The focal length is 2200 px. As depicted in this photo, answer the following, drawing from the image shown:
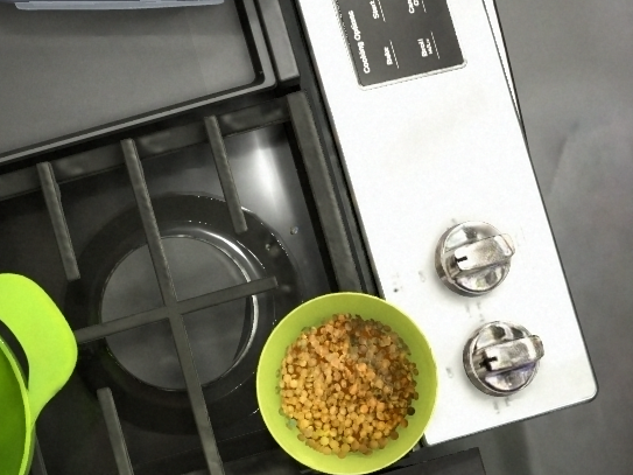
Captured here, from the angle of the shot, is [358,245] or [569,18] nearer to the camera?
[358,245]

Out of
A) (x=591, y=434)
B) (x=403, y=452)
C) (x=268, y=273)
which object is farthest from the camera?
(x=591, y=434)

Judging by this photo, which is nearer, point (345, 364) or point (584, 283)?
point (345, 364)

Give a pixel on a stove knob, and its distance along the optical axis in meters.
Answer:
(458, 262), 1.489 meters

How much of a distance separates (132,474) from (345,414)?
0.15 meters

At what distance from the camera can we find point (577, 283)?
2.44 m

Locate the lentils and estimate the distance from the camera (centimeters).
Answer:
(300, 382), 147.0 centimeters

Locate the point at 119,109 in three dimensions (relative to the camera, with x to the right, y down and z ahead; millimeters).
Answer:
(-135, -88, 1509)

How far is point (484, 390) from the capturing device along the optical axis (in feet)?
4.94

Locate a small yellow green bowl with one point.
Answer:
(427, 403)

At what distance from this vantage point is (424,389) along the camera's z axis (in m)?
1.46

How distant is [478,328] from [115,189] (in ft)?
0.91

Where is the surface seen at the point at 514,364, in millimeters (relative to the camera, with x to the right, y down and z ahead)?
(134, 86, 1482)

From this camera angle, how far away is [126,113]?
4.949ft

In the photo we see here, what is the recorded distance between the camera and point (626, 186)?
2.45 m

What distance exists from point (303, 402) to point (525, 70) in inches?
41.89

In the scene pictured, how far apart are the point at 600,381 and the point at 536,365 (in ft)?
3.07

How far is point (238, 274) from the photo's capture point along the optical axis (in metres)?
1.53

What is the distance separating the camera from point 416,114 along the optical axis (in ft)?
5.04

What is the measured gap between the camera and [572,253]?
2439 millimetres
